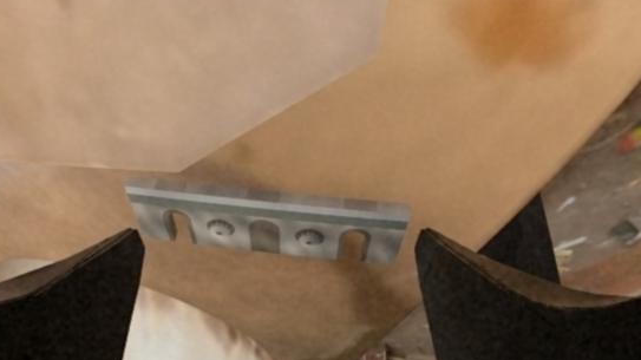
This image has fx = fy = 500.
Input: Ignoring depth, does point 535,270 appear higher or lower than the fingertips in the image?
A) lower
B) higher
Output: A) lower
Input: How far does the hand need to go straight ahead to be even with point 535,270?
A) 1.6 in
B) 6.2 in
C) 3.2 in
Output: C) 3.2 in
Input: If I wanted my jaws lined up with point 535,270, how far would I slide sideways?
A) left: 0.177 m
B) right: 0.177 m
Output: B) right: 0.177 m
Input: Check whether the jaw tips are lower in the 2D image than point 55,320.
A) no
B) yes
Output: A) no
